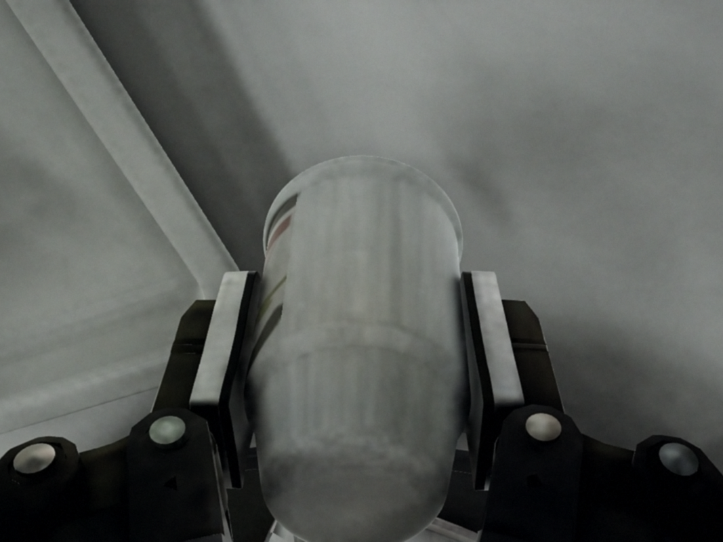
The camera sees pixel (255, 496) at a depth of thirty-one centimetres.
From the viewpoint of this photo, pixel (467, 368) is fourteen centimetres away.
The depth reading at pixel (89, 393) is twenty-five centimetres.
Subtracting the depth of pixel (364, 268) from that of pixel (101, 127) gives six centimetres.
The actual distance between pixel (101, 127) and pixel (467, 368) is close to eleven centimetres.
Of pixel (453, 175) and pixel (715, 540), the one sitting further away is pixel (453, 175).
